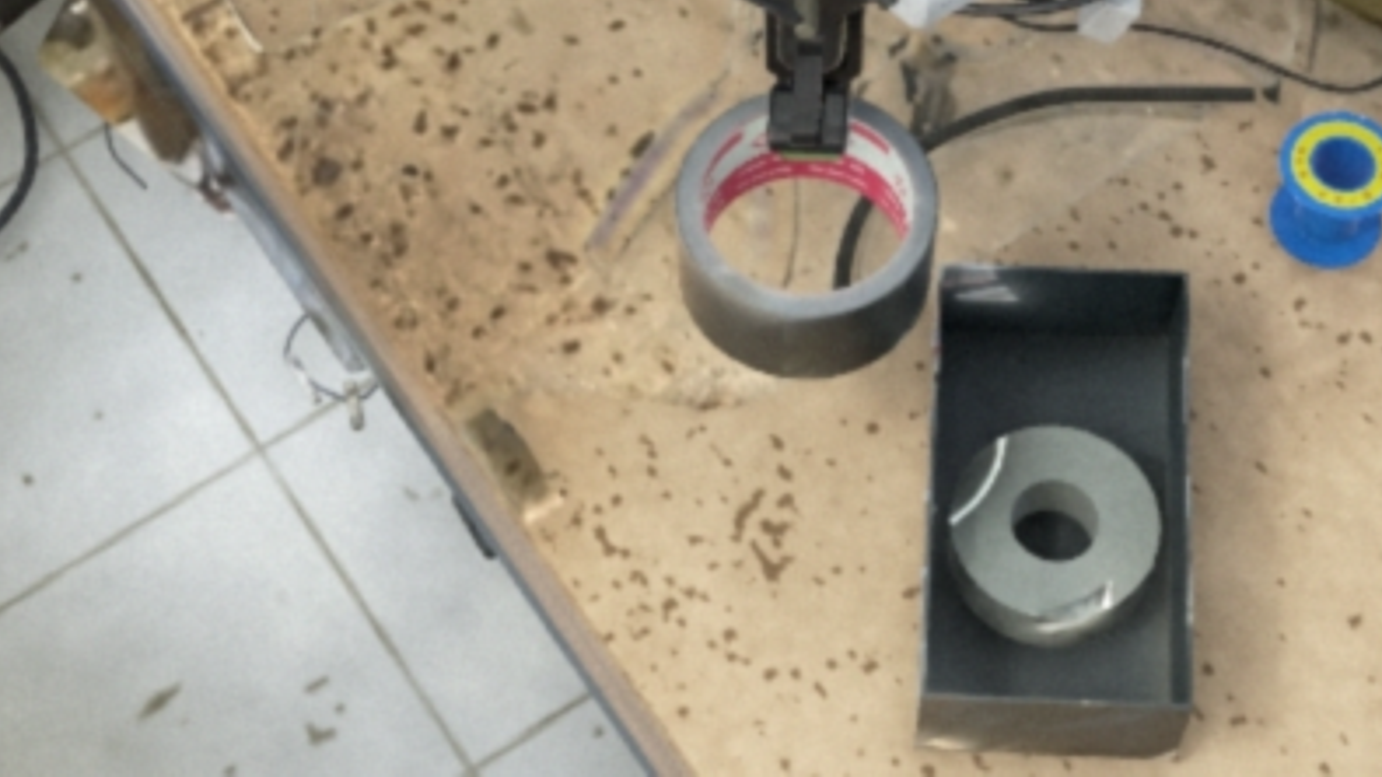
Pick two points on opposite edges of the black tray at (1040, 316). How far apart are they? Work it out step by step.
True span ≈ 19.1 cm
Edge pixels: (1051, 755), (1072, 266)
Span in pixels = √((1072 - 1051)² + (755 - 266)²) = 489 px
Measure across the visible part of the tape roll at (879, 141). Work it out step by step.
True span ≈ 9.6 cm
Edge pixels: (675, 236), (937, 236)
Span in pixels = 937 - 675 = 262 px
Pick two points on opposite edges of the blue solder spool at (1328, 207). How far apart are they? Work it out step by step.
True span ≈ 6.6 cm
Edge pixels: (1309, 265), (1358, 116)
Span in pixels = √((1358 - 1309)² + (265 - 116)²) = 157 px
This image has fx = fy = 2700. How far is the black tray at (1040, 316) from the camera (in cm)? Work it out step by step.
Distance = focal length × true span / span in pixels = 2700 × 19.1 / 489 = 105.5 cm
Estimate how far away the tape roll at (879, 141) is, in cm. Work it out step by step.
Distance = focal length × true span / span in pixels = 2700 × 9.6 / 262 = 98.9 cm
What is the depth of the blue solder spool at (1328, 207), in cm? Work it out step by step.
Distance = focal length × true span / span in pixels = 2700 × 6.6 / 157 = 113.5 cm
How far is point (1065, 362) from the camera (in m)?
1.10
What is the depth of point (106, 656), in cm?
188.3
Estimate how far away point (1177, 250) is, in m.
1.13
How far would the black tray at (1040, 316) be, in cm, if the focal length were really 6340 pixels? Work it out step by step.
Distance = focal length × true span / span in pixels = 6340 × 19.1 / 489 = 247.6 cm
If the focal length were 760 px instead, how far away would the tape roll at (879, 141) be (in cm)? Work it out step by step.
Distance = focal length × true span / span in pixels = 760 × 9.6 / 262 = 27.8 cm
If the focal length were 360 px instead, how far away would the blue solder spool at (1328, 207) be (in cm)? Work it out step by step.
Distance = focal length × true span / span in pixels = 360 × 6.6 / 157 = 15.1 cm
